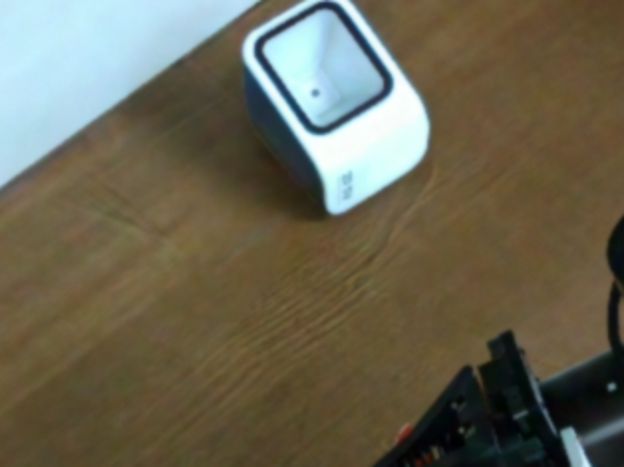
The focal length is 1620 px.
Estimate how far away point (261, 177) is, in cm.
114.8
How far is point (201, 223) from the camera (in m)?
1.133
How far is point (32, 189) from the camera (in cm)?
115.8
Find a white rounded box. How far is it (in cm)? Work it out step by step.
Location: (358, 118)
Opposite edges: (271, 20), (385, 185)
Size in pixels = √((385 − 271)² + (185 − 20)²) = 201 px
True size ≈ 13.8 cm
Distance from the camera = focal length × true size ÷ size in pixels = 1620 × 13.8 ÷ 201 = 111.2 cm
